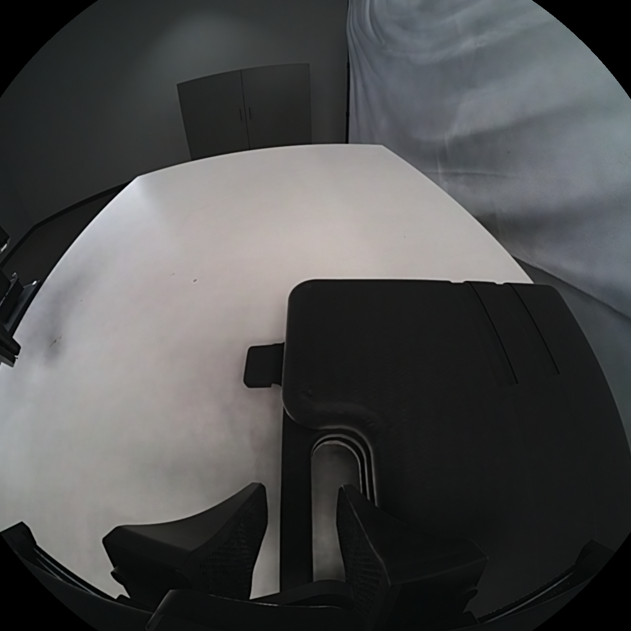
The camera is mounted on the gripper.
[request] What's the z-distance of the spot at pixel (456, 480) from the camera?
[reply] I'd say 76 mm.
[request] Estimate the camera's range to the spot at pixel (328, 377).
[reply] 109 mm.
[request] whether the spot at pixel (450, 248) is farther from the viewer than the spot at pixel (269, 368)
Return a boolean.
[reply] True
